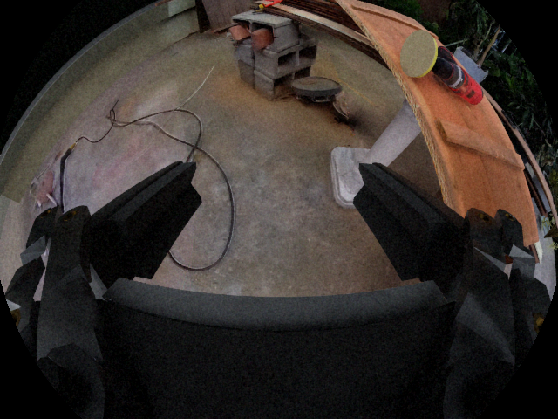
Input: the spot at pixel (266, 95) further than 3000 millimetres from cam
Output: No.
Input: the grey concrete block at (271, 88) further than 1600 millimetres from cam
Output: No.
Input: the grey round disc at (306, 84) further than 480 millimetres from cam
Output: Yes.
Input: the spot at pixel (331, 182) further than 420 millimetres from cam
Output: Yes.
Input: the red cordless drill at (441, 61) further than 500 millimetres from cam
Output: No.
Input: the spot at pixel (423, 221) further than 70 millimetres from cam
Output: No.
